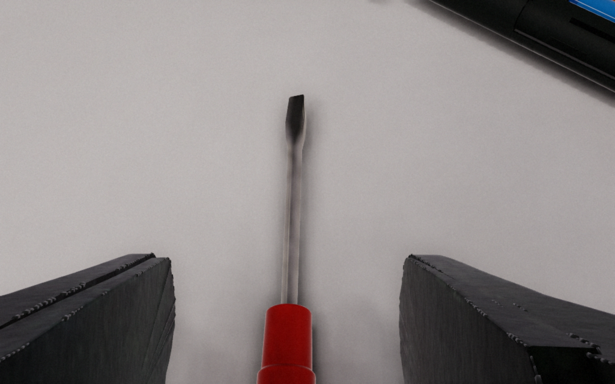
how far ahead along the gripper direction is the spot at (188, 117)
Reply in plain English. The gripper's remaining advance to be level with the spot at (188, 117) is 6.4 cm.
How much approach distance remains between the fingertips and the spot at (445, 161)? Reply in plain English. In the gripper's forward direction, the gap from the tips to the spot at (445, 161) measures 5.2 cm.
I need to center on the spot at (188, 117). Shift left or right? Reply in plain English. To line up with the spot at (188, 117), the gripper must shift left.
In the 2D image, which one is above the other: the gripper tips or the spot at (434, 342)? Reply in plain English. The gripper tips appear above the spot at (434, 342) in the 2D image.
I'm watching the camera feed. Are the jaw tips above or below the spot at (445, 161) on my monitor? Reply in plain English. The jaw tips appear below the spot at (445, 161) in the 2D image.
